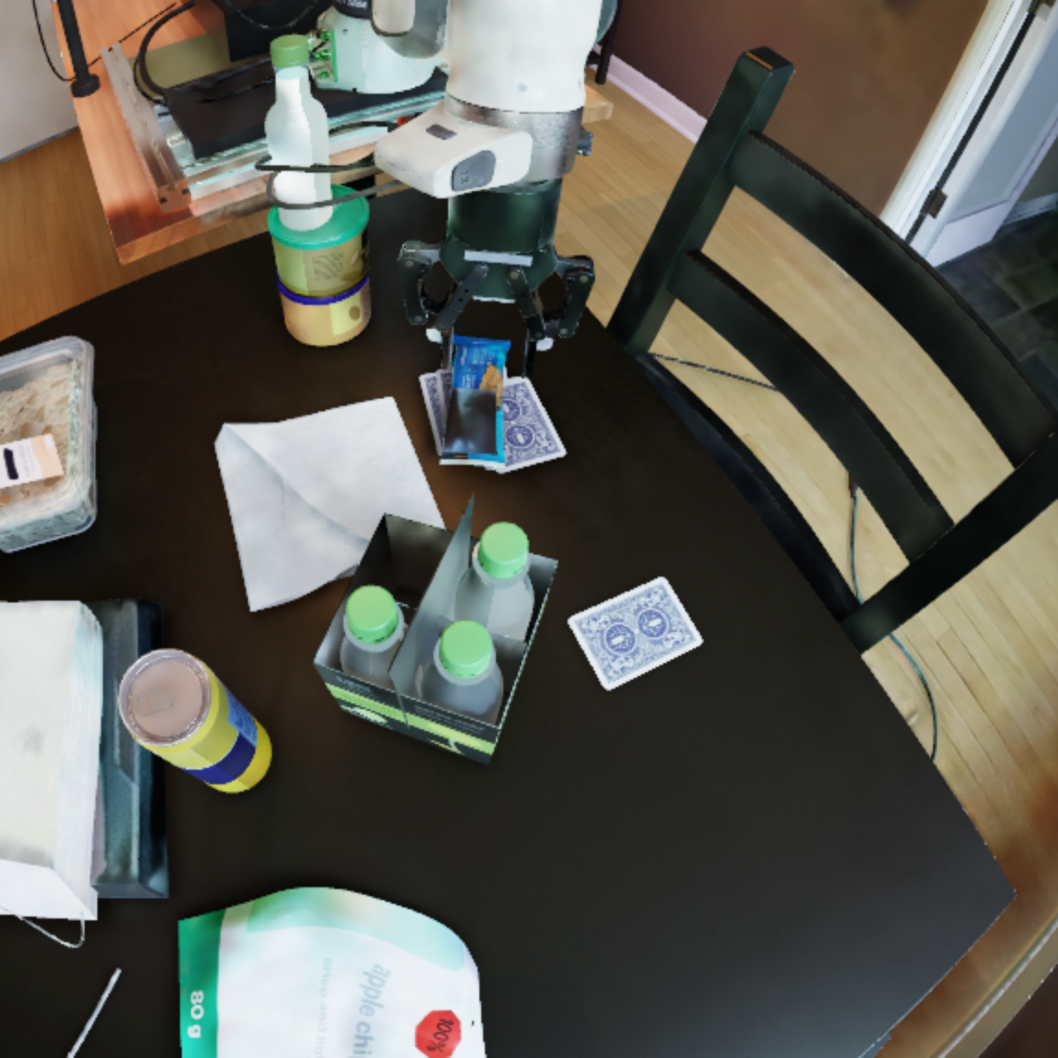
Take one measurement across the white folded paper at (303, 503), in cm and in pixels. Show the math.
Actual span ≈ 16.1 cm
Endpoints: (231, 519), (424, 477)
Span in the image = √((424 − 231)² + (519 − 477)²) = 198 px
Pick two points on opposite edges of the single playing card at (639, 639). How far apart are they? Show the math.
Actual span ≈ 6.2 cm
Endpoints: (618, 597), (653, 668)
Span in the image = √((653 − 618)² + (668 − 597)²) = 79 px
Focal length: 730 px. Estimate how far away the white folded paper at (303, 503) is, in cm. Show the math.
Distance = focal length × actual span ÷ span in the image = 730 × 16.1 ÷ 198 = 59.4 cm
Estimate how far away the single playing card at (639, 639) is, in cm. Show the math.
Distance = focal length × actual span ÷ span in the image = 730 × 6.2 ÷ 79 = 57.3 cm
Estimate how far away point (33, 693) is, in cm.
38.0
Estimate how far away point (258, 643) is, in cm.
50.4
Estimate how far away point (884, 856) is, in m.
0.477
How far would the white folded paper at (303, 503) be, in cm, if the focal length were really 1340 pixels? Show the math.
Distance = focal length × actual span ÷ span in the image = 1340 × 16.1 ÷ 198 = 109.0 cm
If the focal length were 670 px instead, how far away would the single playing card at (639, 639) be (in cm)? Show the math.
Distance = focal length × actual span ÷ span in the image = 670 × 6.2 ÷ 79 = 52.6 cm
